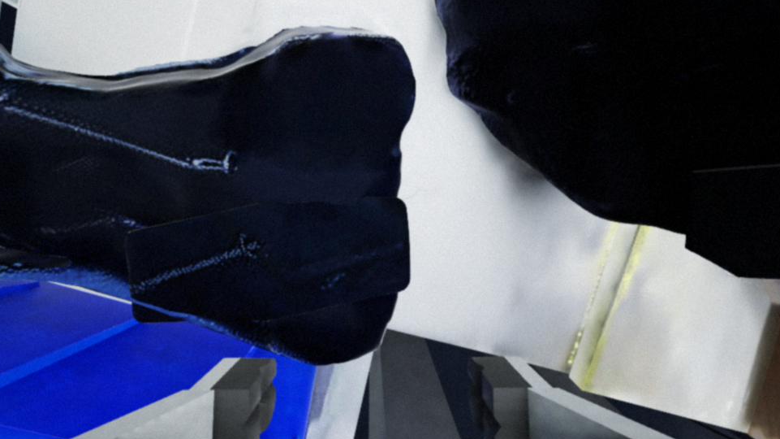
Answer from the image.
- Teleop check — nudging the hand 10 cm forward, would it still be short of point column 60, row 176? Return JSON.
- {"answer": true}
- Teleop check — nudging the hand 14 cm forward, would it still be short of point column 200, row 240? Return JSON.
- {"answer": true}
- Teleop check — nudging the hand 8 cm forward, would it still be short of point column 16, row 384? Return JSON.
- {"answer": true}
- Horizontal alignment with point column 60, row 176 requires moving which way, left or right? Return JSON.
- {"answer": "left"}
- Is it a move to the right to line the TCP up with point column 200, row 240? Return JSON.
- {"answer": false}
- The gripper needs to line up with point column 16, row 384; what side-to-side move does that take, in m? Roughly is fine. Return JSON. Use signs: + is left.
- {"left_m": 0.28}
